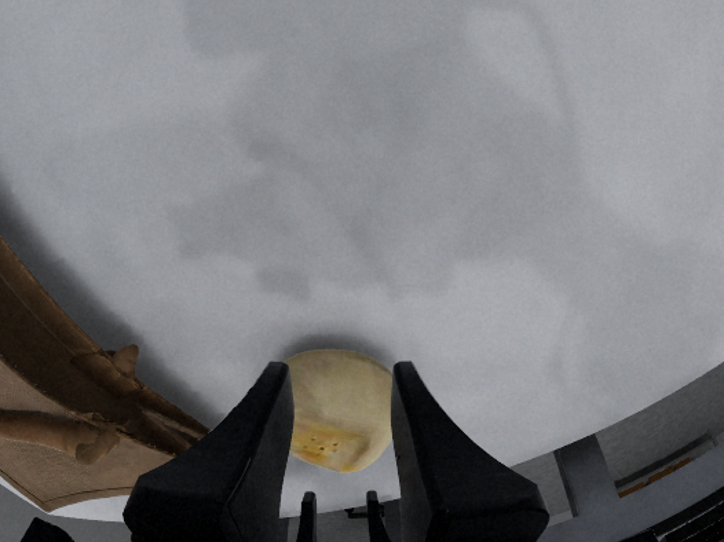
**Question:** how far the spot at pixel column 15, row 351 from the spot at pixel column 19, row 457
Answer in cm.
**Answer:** 10.8 cm

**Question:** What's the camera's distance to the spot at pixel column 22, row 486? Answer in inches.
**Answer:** 8.7 in

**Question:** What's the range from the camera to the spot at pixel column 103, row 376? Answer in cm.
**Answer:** 16.9 cm

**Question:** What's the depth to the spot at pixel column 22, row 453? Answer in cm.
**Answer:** 18.6 cm

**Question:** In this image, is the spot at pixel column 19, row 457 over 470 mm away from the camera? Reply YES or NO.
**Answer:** NO

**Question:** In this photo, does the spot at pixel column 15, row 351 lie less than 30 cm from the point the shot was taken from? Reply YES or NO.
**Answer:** YES

